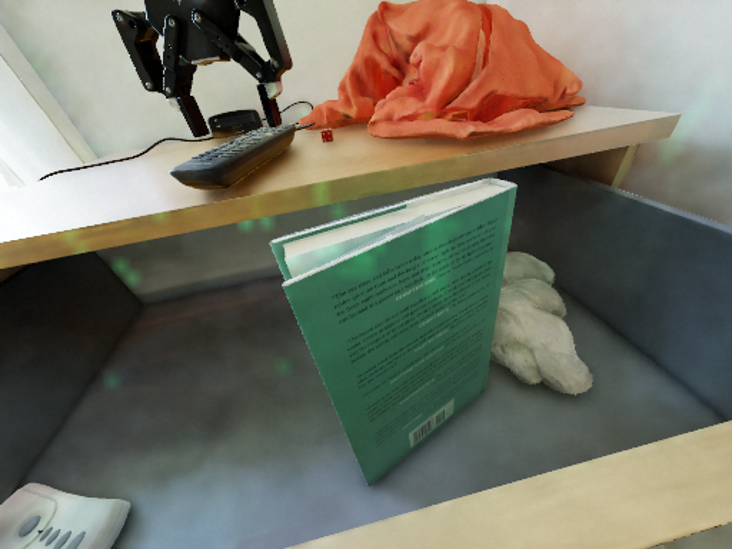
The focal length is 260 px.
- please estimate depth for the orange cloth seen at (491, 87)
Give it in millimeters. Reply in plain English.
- Somewhere near 278 millimeters.
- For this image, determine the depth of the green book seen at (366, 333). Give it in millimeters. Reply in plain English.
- 152 millimeters from the camera.
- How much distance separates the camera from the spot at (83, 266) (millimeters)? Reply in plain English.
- The spot at (83, 266) sits about 402 millimeters away.
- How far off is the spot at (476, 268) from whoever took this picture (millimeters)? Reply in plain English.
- The depth is 183 millimeters.
